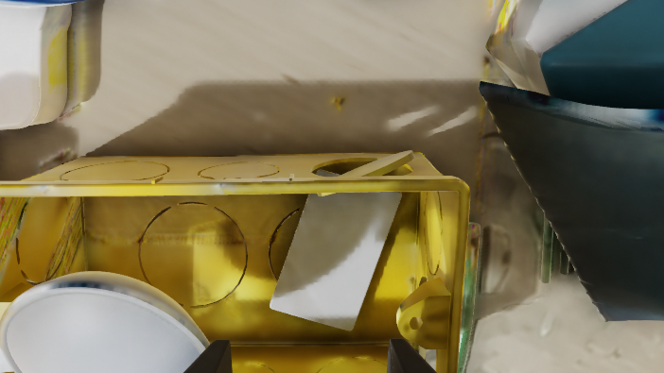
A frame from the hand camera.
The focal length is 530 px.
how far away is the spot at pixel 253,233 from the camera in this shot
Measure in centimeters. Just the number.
15.6
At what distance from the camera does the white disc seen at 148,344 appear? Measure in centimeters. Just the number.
9.9
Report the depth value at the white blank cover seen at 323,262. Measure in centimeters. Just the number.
15.2
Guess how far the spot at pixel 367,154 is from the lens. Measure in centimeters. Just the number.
15.2
